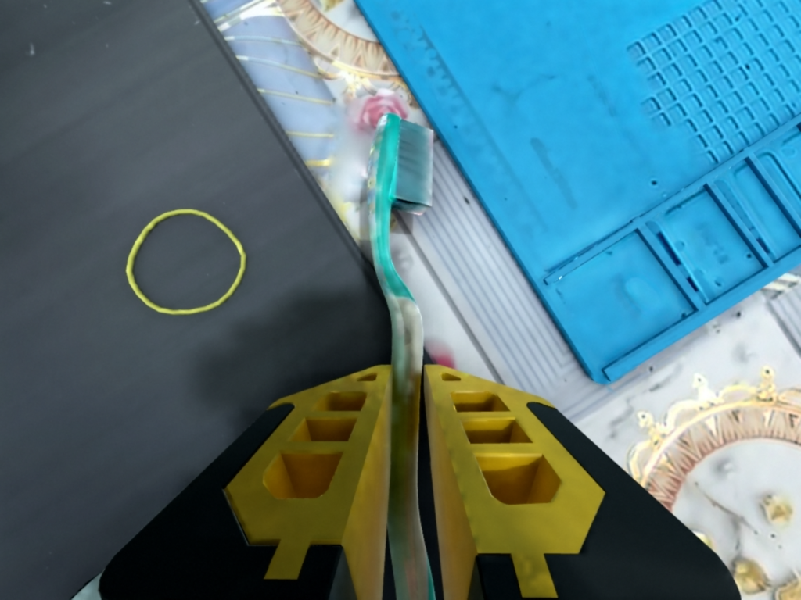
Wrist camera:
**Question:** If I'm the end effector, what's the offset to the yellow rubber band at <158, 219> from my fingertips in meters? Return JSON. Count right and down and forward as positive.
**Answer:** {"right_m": -0.103, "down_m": -0.040, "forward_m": 0.047}

